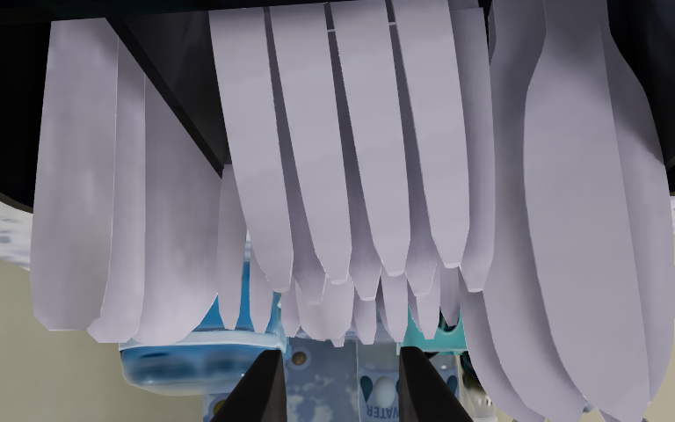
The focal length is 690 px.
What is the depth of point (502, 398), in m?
0.137
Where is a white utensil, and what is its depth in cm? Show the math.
Position in the image: (583, 265)
Opposite edges: (527, 220), (626, 206)
Size in pixels = sqrt((626 - 527)**2 + (220 - 206)**2) = 100 px
True size ~ 1.9 cm
Depth = focal length * true size / size in pixels = 690 * 1.9 / 100 = 13.1 cm
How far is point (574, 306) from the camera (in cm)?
13.3
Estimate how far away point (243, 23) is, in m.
0.076
